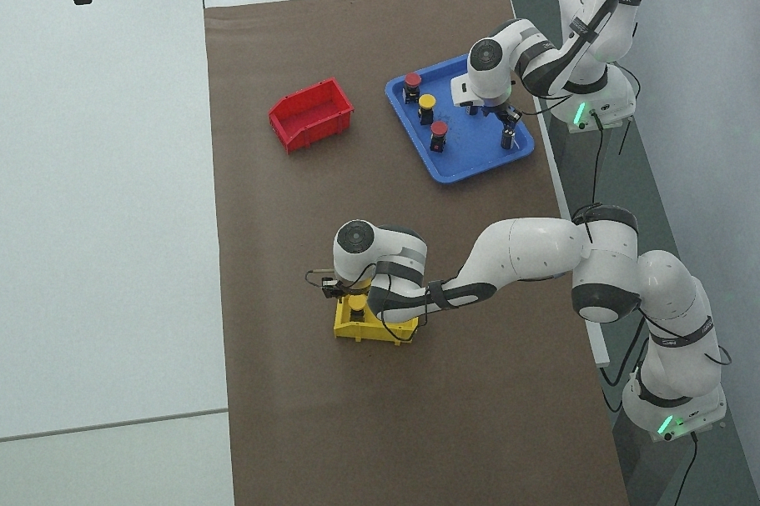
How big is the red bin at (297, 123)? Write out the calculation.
Real size ≈ 19.8 cm
Edges: (274, 131), (348, 100)
Apparent size = sqrt((348 - 274)^2 + (131 - 100)^2) = 80 px
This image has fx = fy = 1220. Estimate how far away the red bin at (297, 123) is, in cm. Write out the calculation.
Depth = focal length * real size / apparent size = 1220 * 19.8 / 80 = 301.9 cm
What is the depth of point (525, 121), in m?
2.959
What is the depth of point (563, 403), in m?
2.578
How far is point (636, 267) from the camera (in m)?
2.166
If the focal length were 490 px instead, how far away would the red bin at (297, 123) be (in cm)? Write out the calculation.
Depth = focal length * real size / apparent size = 490 * 19.8 / 80 = 121.3 cm
